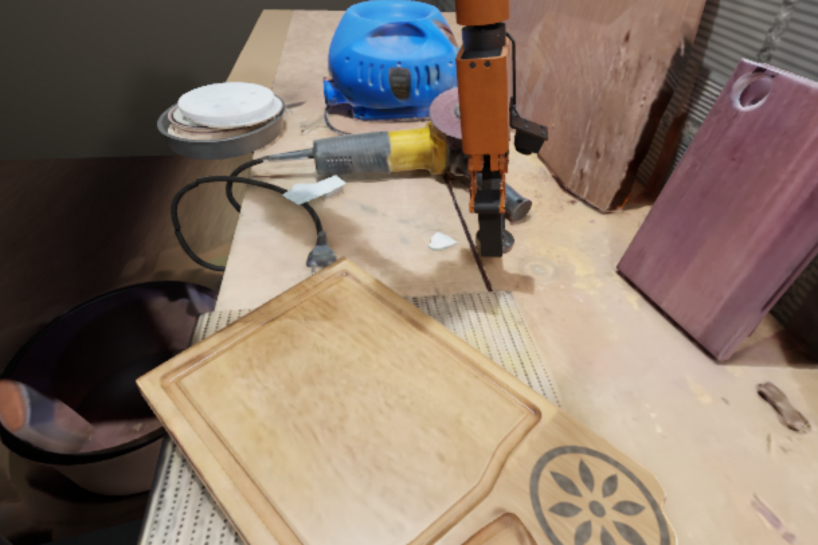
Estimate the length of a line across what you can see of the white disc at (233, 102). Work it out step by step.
Real size ≈ 14.5 cm
Endpoints: (178, 102), (273, 102)
Size in the image = 273 − 178 = 95 px
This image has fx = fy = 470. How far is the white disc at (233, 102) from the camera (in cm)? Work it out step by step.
Distance = focal length × real size / size in the image = 470 × 14.5 / 95 = 71.7 cm
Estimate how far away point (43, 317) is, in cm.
156.4
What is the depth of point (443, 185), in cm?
68.5
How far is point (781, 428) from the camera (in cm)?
39.3
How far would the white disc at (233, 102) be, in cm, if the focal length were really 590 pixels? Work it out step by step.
Distance = focal length × real size / size in the image = 590 × 14.5 / 95 = 90.1 cm
